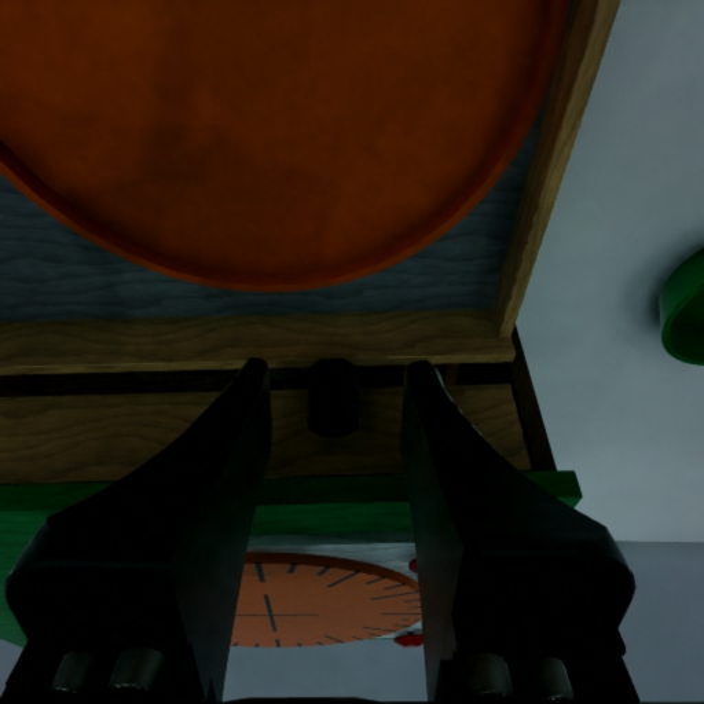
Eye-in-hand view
Question: From the camera's point of view, is the point at [488, 91] more than 8 cm away? Reply YES or NO.
Answer: YES

Question: whether the point at [535, 310] is farther from the viewer than the point at [623, 509]
Reply YES or NO.
Answer: NO

Question: how far away is the point at [184, 164] from the camera in this shot
(Unit: centimetres) Answer in a sentence.
Answer: It's roughly 13.9 cm from the lens.

Question: How far is the point at [623, 102] to the point at [535, 310]? (Unit: centimetres) Tell me briefly.
Answer: Best guess: 9.8 cm.

